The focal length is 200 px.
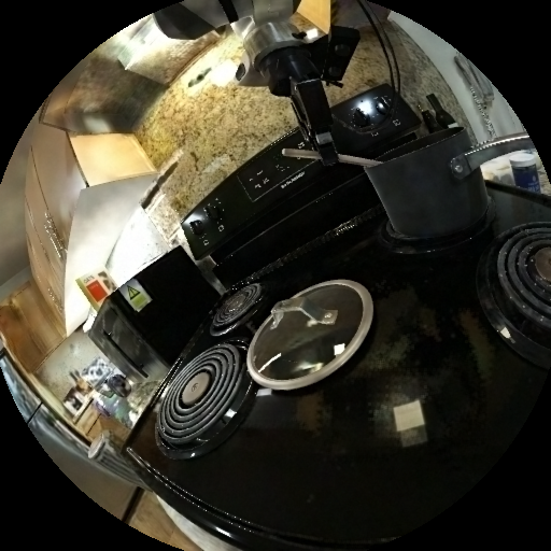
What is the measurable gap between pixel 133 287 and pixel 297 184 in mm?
489

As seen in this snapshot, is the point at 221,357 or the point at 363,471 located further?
the point at 221,357

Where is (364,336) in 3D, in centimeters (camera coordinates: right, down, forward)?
(8.2, 5.6, 16.6)

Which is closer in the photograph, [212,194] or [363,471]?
[363,471]

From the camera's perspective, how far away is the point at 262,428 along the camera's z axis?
14.9 cm

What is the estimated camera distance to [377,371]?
0.450 ft

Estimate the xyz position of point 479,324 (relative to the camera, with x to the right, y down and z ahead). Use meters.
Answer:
(0.162, 0.039, 0.095)

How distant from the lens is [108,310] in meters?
0.367

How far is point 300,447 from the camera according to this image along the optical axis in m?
0.114

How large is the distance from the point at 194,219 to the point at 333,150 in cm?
48.5

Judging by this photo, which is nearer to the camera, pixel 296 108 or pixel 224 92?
pixel 296 108

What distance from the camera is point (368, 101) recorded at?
1.041 feet

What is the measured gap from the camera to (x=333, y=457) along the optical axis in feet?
0.308

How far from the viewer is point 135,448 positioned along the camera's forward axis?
0.186 metres

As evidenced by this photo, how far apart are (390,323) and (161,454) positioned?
0.330 metres

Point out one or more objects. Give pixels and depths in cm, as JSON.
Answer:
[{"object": "glass pot lid", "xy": [294, 350], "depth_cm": 20.1}, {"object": "dark bottle", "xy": [426, 113], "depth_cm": 27.7}, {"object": "stove burner coil", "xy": [220, 384], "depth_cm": 22.4}]

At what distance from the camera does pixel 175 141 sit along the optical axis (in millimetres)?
526

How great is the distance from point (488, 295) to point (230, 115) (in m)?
0.699
